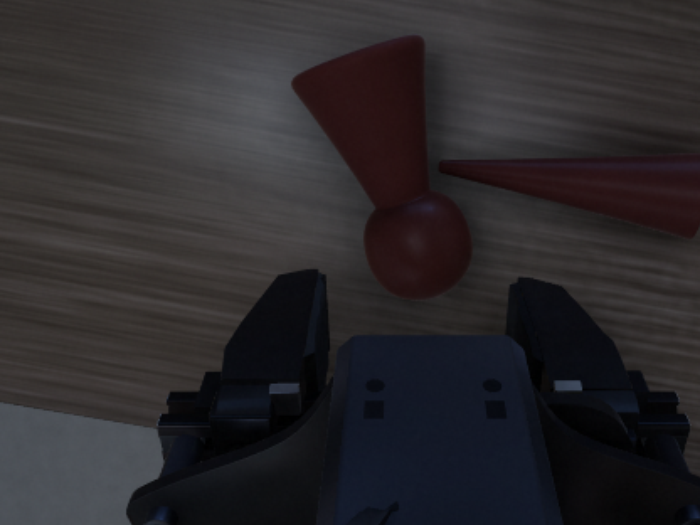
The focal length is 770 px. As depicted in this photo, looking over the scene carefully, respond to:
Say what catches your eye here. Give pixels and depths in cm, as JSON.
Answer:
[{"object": "red cone", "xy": [616, 185], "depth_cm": 21.1}]

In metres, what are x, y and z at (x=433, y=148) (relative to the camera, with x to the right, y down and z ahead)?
(0.025, -0.035, 0.233)

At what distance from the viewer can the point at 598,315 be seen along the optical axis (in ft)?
0.764

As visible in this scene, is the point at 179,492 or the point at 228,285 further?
the point at 228,285

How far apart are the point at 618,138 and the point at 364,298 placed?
0.091 meters

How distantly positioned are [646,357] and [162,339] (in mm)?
151

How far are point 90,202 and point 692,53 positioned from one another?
189 mm

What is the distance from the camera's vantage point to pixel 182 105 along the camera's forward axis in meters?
0.239

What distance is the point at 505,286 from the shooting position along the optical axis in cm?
23.5

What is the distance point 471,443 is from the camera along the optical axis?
0.315 feet

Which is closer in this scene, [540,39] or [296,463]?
[296,463]

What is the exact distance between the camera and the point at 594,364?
0.145 metres

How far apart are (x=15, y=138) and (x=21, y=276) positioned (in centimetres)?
4.3

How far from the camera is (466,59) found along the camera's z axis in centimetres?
22.9

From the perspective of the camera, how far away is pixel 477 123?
0.756ft

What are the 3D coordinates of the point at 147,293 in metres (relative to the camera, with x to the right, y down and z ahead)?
(-0.063, 0.010, 0.246)

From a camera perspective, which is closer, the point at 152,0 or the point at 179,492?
the point at 179,492

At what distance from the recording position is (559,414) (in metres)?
0.129
